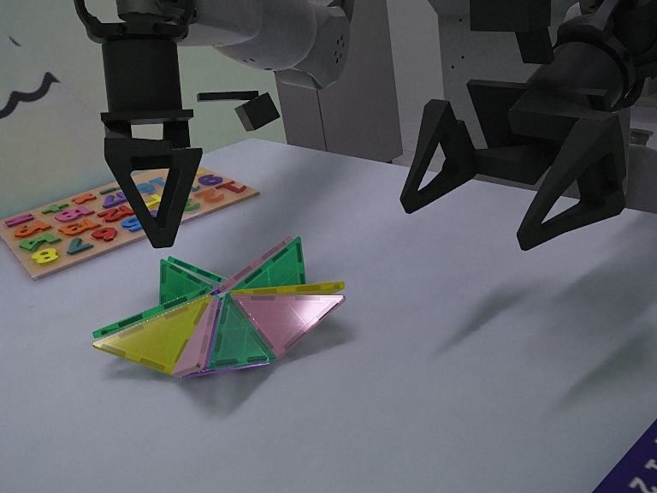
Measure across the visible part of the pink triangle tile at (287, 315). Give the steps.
Actual size ≈ 4.6 cm
Edge pixels: (287, 294), (287, 352)
Apparent size = 352 - 294 = 58 px
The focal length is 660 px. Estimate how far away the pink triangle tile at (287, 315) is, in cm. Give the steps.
Distance from the camera = focal length · actual size / apparent size = 660 · 4.6 / 58 = 52.3 cm
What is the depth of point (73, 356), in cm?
56.7
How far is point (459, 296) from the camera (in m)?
0.558
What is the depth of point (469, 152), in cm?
48.3
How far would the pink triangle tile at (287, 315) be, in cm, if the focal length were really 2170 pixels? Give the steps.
Distance from the camera = focal length · actual size / apparent size = 2170 · 4.6 / 58 = 172.1 cm
